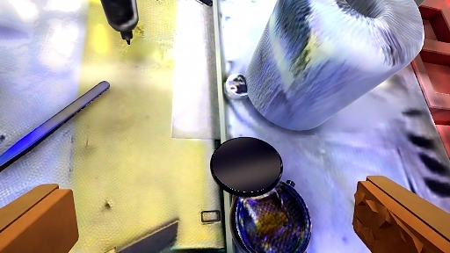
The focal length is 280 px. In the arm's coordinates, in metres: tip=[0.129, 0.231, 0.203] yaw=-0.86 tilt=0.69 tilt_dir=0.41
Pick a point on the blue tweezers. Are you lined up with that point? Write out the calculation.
Blue tweezers: at (18, 149)
Spot straight below the gripper: (164, 245)
Error right in the picture ≈ -0.112 m
Error up in the picture ≈ 0.069 m
Picture right, in the arm's axes = (cos(yaw), sin(yaw)) = (cos(-0.86), sin(-0.86)) = (0.652, -0.758)
Picture up, in the arm's axes = (-sin(yaw), cos(yaw)) = (0.758, 0.652)
Move = error right · picture right + error up · picture up = -0.112 · (0.652, -0.758) + 0.069 · (0.758, 0.652) = (-0.021, 0.130) m
Target = tip + move = (0.129, 0.231) + (-0.021, 0.130) = (0.108, 0.361) m
Length of the move = √((-0.021)² + 0.130²) = 0.132 m
Lined up (within 0.02 m)? 0.132 ≥ 0.02, so no
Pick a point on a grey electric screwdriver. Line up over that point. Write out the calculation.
Grey electric screwdriver: at (117, 18)
Spot straight below the gripper: (164, 245)
Error right in the picture ≈ -0.050 m
Error up in the picture ≈ 0.167 m
Picture right, in the arm's axes = (cos(yaw), sin(yaw)) = (cos(-0.86), sin(-0.86)) = (0.652, -0.758)
Picture up, in the arm's axes = (-sin(yaw), cos(yaw)) = (0.758, 0.652)
Move = error right · picture right + error up · picture up = -0.050 · (0.652, -0.758) + 0.167 · (0.758, 0.652) = (0.094, 0.147) m
Target = tip + move = (0.129, 0.231) + (0.094, 0.147) = (0.223, 0.378) m
Length of the move = √(0.094² + 0.147²) = 0.174 m
Lined up already (within 0.02 m)? 0.174 ≥ 0.02, so no
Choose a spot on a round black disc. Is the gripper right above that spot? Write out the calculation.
Round black disc: at (228, 167)
Spot straight below the gripper: (164, 245)
Error right in the picture ≈ 0.030 m
Error up in the picture ≈ 0.038 m
Picture right, in the arm's axes = (cos(yaw), sin(yaw)) = (cos(-0.86), sin(-0.86)) = (0.652, -0.758)
Picture up, in the arm's axes = (-sin(yaw), cos(yaw)) = (0.758, 0.652)
Move = error right · picture right + error up · picture up = 0.030 · (0.652, -0.758) + 0.038 · (0.758, 0.652) = (0.048, 0.002) m
Target = tip + move = (0.129, 0.231) + (0.048, 0.002) = (0.177, 0.233) m
Length of the move = √(0.048² + 0.002²) = 0.048 m
Lined up (within 0.02 m)? 0.048 ≥ 0.02, so no
